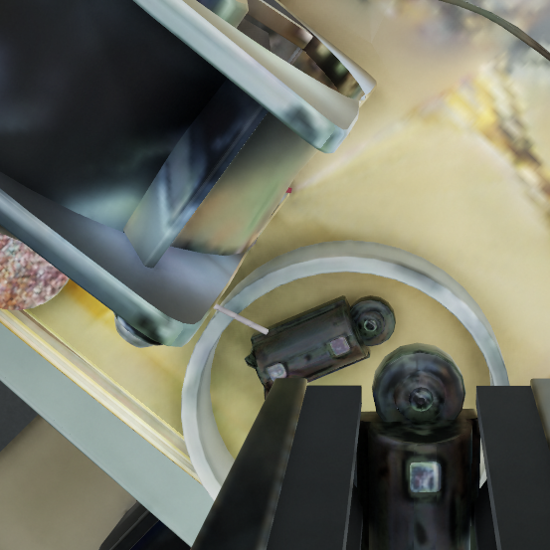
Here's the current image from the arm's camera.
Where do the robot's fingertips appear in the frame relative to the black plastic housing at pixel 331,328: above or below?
below
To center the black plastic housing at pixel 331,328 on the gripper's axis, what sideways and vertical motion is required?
left 21 mm, then down 21 mm
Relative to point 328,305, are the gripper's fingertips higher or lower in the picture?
lower
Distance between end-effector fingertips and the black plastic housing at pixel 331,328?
113 mm
